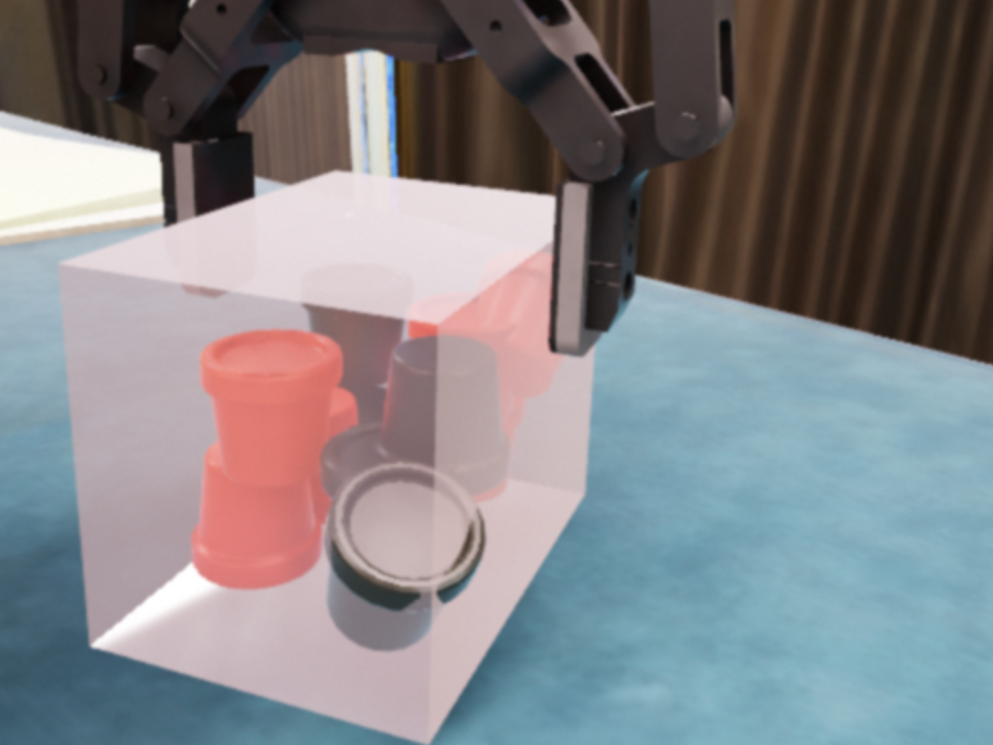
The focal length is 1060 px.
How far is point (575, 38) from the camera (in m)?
0.22
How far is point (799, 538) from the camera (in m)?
0.28
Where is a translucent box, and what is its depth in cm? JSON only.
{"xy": [291, 493], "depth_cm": 19.5}
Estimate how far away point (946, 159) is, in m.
0.74
